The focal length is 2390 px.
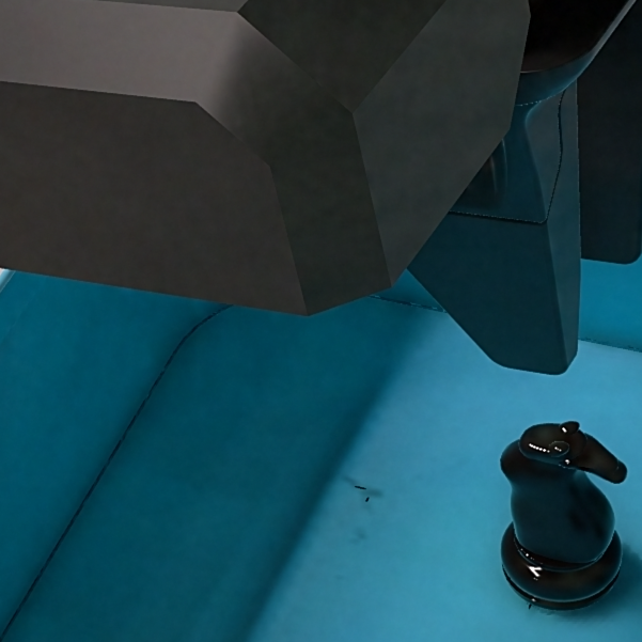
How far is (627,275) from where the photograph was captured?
0.39m

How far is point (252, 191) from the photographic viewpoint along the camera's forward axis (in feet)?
0.67

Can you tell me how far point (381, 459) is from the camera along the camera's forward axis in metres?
0.38

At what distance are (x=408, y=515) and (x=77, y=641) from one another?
5.5cm

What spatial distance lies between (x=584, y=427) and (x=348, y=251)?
183 millimetres

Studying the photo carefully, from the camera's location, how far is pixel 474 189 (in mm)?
287

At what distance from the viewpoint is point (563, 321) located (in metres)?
0.30

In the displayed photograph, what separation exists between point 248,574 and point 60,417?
3.7 cm

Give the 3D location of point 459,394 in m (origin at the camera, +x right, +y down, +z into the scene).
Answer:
(0.023, 0.012, 0.392)

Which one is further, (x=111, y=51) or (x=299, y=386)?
(x=299, y=386)

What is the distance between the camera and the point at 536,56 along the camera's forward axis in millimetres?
245

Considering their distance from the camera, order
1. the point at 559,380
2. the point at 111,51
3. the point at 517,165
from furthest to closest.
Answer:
the point at 559,380 > the point at 517,165 > the point at 111,51

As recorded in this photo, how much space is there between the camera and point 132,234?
0.703ft

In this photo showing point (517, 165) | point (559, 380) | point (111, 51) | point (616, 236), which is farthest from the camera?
point (559, 380)

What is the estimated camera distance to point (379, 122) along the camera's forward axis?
0.20 metres

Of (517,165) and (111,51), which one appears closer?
(111,51)

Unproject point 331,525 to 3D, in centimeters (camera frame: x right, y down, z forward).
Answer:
(0.2, 3.2, 37.1)

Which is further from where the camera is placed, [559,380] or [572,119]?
[559,380]

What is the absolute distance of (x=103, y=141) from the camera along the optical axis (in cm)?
20.8

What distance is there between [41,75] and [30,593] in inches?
6.66

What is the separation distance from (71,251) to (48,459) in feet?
0.48

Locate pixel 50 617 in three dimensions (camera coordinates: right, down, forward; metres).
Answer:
(-0.041, 0.045, 0.360)

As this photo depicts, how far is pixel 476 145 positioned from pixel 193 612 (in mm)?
154
